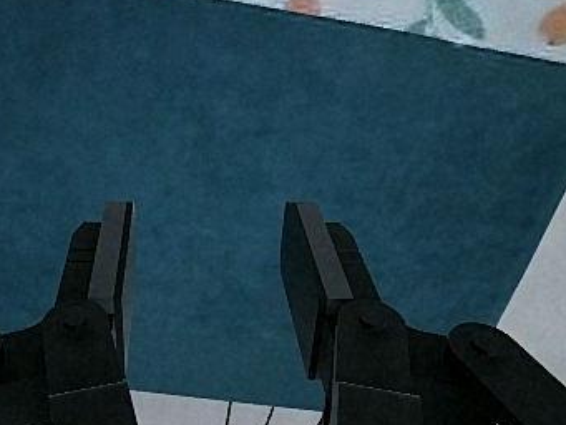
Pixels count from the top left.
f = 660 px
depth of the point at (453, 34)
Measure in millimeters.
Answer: Roughly 431 mm from the viewpoint.
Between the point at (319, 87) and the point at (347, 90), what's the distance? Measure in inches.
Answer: It's about 0.7 in.
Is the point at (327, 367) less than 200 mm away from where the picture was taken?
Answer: Yes.
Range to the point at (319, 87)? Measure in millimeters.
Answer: I'd estimate 438 mm.
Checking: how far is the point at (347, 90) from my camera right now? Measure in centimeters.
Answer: Approximately 44.2 cm.
